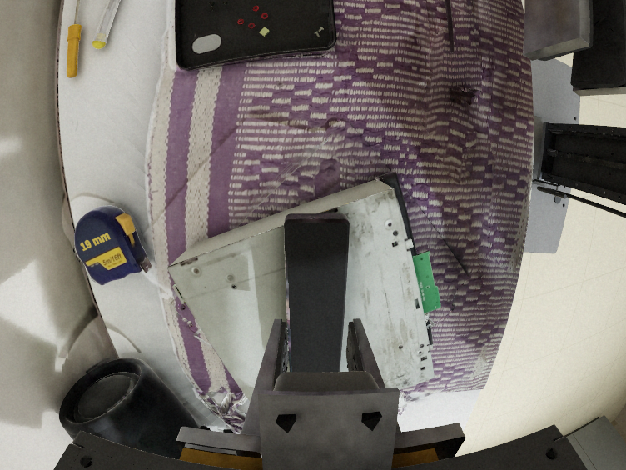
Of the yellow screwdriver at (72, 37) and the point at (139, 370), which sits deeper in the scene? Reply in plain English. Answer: I'd go with the point at (139, 370).
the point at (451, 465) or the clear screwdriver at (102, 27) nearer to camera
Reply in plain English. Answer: It's the point at (451, 465).
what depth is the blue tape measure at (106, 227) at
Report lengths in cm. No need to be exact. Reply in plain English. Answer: 20 centimetres, roughly.
